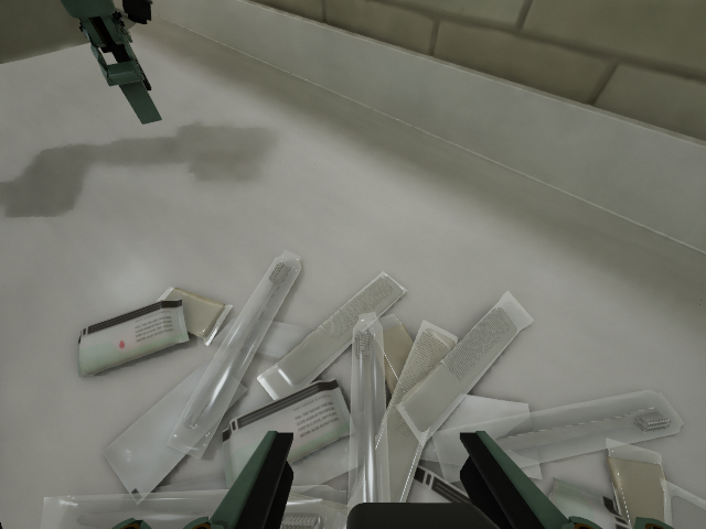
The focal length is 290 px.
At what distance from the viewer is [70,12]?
0.272 meters

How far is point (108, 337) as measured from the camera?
0.253 m

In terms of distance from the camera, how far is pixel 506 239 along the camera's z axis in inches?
13.54

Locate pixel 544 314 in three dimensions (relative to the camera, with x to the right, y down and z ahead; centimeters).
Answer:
(18.8, 4.9, 28.7)

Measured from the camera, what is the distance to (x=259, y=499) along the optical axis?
0.097 meters

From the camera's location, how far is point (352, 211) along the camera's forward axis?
0.371 m

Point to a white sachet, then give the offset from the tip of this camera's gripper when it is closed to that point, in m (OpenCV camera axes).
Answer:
[150,463], offset (-0.156, 0.054, 0.060)

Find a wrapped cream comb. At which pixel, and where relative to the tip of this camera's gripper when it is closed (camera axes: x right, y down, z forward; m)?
[292,377], offset (-0.061, 0.006, 0.094)

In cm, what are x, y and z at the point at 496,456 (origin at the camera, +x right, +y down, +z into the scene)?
(5.8, 7.7, 11.7)

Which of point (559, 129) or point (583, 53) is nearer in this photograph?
point (583, 53)

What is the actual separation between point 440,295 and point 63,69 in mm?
892

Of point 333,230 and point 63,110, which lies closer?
point 333,230

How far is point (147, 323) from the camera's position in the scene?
10.15 inches

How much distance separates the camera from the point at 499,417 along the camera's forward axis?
0.227m

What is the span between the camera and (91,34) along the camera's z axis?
0.286m

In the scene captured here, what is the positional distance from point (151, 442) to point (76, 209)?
325mm

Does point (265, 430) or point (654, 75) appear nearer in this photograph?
point (265, 430)

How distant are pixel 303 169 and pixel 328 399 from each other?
0.315m

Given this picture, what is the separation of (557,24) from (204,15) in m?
0.761

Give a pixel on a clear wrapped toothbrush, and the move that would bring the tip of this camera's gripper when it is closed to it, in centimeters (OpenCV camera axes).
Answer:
[371, 435], offset (0.2, 3.2, 5.5)
